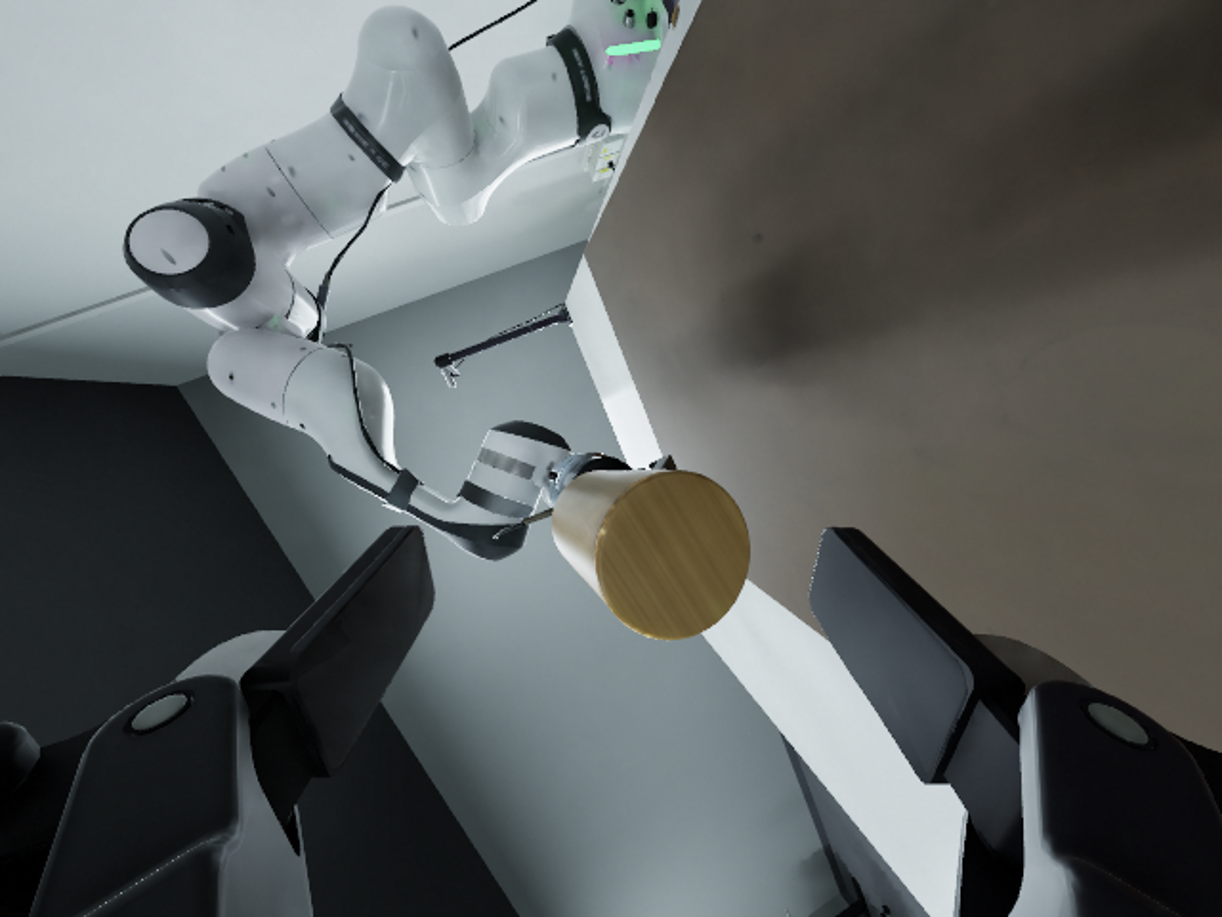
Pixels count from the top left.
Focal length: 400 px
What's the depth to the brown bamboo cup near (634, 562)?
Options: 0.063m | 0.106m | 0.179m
0.179m
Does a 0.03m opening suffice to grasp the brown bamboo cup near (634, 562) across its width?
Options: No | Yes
No
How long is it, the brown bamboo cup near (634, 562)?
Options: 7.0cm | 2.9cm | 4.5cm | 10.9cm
10.9cm
